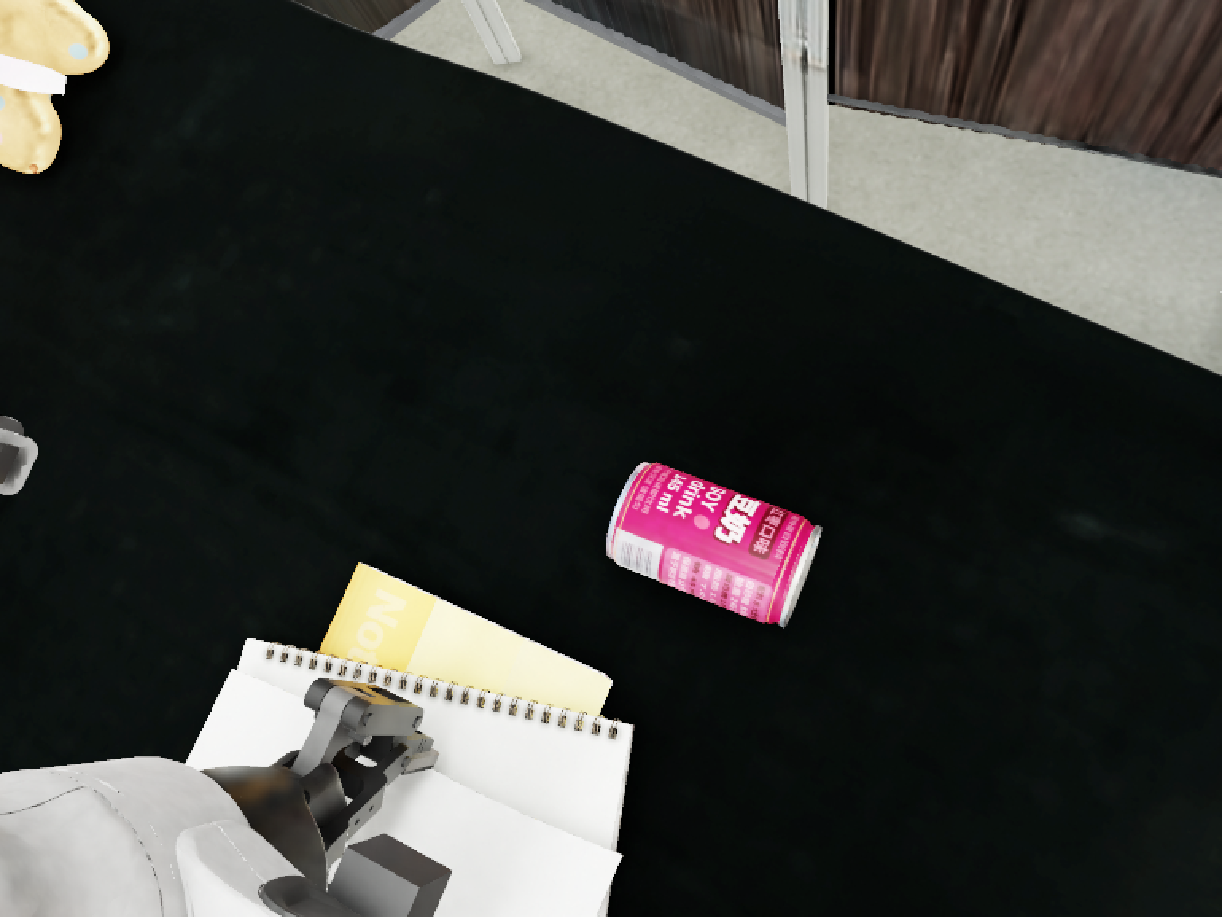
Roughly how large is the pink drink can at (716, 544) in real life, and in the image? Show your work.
Actual size ≈ 8.9 cm
Opposite edges: (615, 507), (804, 577)
Apparent size = √((804 - 615)² + (577 - 507)²) = 202 px
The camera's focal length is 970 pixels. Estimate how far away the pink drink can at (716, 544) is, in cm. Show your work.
Depth = focal length × actual size / apparent size = 970 × 8.9 / 202 = 42.7 cm
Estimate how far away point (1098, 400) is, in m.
0.453
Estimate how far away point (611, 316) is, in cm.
51.5
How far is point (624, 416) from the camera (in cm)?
50.2
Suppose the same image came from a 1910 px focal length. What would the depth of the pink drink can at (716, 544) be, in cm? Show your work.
Depth = focal length × actual size / apparent size = 1910 × 8.9 / 202 = 84.2 cm
